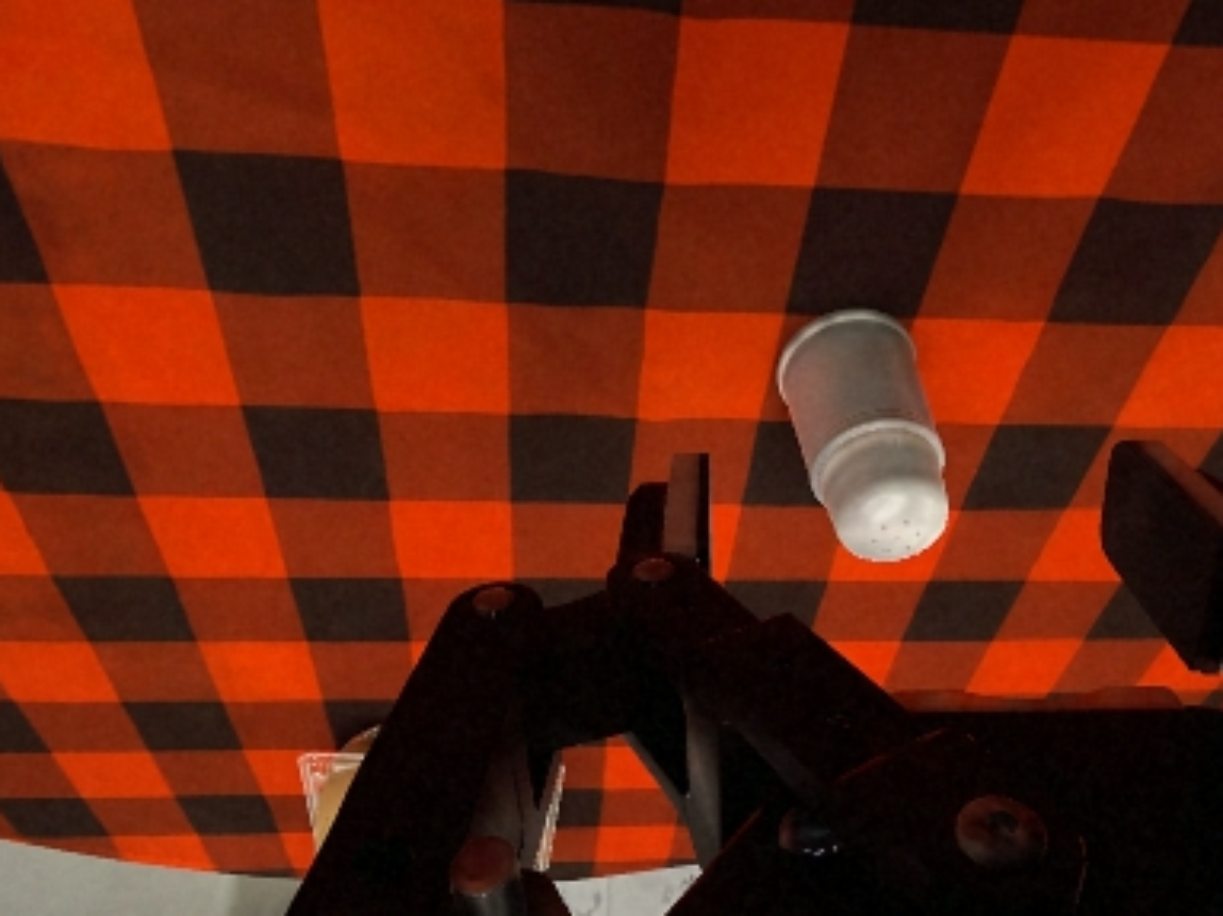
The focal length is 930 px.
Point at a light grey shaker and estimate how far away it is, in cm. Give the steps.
Location: (863, 368)
Opposite edges: (801, 453), (932, 418)
Apparent size = sqrt((932 - 801)^2 + (453 - 418)^2) = 136 px
True size ≈ 3.6 cm
Depth = focal length * true size / apparent size = 930 * 3.6 / 136 = 24.6 cm
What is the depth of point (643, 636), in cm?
10.7
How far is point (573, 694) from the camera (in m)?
0.11
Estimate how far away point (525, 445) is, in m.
0.30
